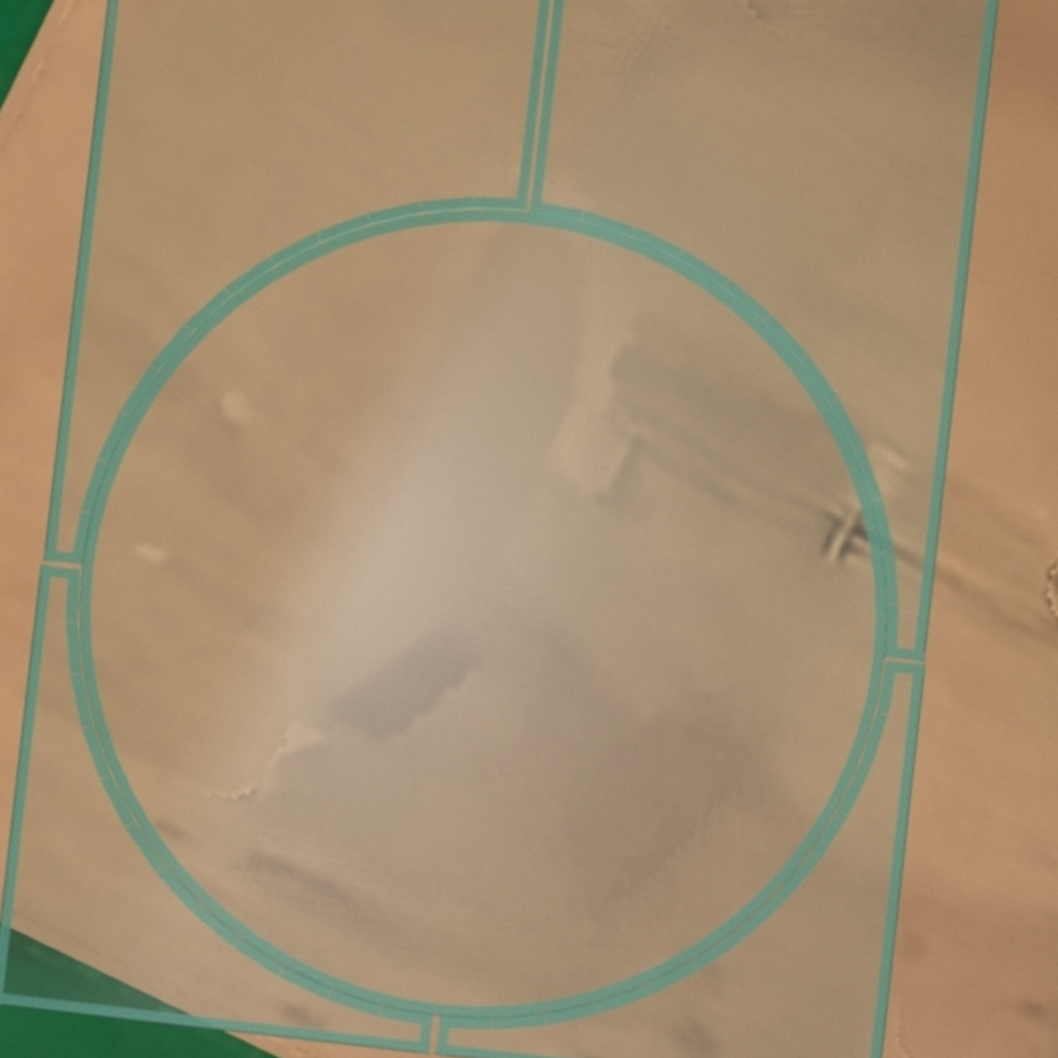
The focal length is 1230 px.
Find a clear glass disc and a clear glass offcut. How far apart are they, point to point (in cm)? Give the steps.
Clear glass disc: pixel (427, 602), depth ≈ 27.7 cm
Clear glass offcut: pixel (808, 1007), depth ≈ 27.6 cm
Offset across the image ≈ 12.5 cm
Depth offset = 27.7 - 27.6 = 0.1 cm
Total distance = √(offset across the image² + depth offset²) = √(12.5² + 0.1²) = 12.5 cm
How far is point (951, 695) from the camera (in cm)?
27.8
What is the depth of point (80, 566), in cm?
28.0
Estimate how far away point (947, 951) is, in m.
0.278
